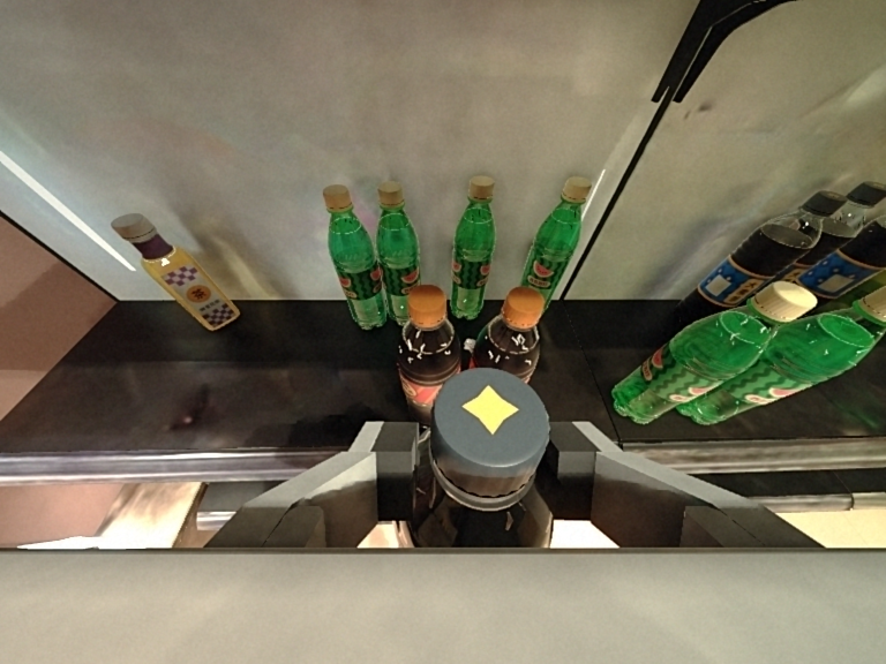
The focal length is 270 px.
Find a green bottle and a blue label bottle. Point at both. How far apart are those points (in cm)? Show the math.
Green bottle: pixel (556, 228), depth ≈ 36.0 cm
Blue label bottle: pixel (770, 249), depth ≈ 36.9 cm
Offset in the image plane ≈ 29.9 cm
Depth offset = 36.9 − 36.0 = 0.9 cm
Total distance = √(offset in the image plane² + depth offset²) = √(29.9² + 0.9²) = 29.9 cm
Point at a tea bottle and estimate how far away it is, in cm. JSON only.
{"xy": [181, 268], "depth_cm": 38.6}
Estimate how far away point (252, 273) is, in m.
0.47
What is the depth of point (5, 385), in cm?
52.8
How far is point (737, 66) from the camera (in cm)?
27.6
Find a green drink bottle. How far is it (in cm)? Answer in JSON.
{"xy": [644, 394], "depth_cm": 34.1}
